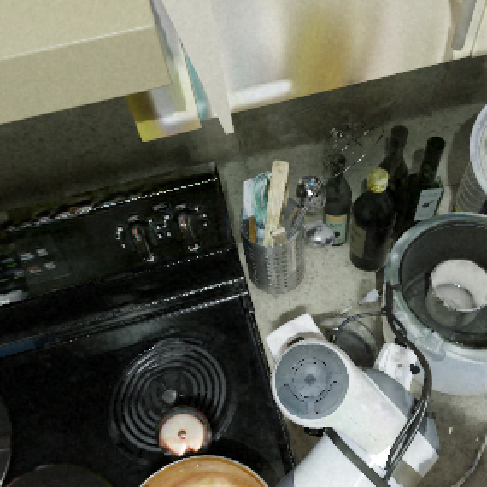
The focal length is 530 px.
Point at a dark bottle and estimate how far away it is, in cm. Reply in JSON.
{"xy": [364, 224], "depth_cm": 96.0}
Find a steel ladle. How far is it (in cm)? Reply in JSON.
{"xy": [316, 236], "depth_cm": 92.2}
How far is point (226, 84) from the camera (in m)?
0.47
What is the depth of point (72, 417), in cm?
92.6
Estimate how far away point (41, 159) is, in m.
0.81
